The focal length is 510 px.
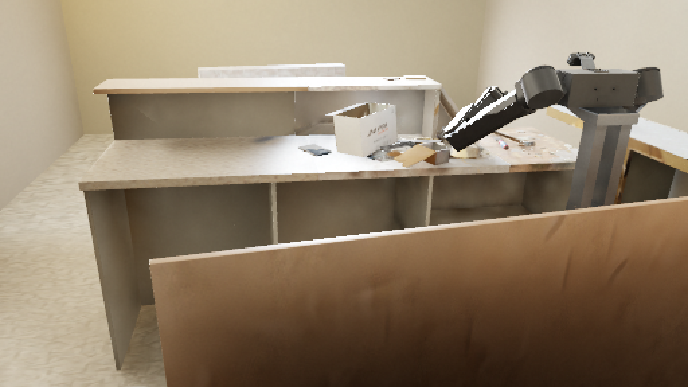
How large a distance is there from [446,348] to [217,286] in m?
0.540

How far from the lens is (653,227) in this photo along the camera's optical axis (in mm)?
1189

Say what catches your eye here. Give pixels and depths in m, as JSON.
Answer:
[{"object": "white cardboard box", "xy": [379, 124], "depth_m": 2.306}]

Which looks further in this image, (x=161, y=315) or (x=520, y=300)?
(x=520, y=300)

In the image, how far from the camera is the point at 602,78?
173.9 cm

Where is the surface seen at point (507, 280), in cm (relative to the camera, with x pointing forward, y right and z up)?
(111.6, 35.8, -19.0)

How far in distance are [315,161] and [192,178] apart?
21.09 inches

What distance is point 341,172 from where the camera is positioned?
85.42 inches

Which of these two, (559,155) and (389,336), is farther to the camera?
(559,155)

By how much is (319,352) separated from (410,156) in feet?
4.429

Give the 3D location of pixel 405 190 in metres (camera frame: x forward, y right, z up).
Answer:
(2.658, 0.319, 0.018)

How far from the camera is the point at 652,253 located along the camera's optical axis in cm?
122.0

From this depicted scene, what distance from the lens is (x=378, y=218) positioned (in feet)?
9.515

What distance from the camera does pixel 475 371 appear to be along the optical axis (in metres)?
1.191

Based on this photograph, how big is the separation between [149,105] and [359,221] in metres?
1.257

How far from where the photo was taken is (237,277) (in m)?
0.923

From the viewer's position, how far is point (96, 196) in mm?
2129
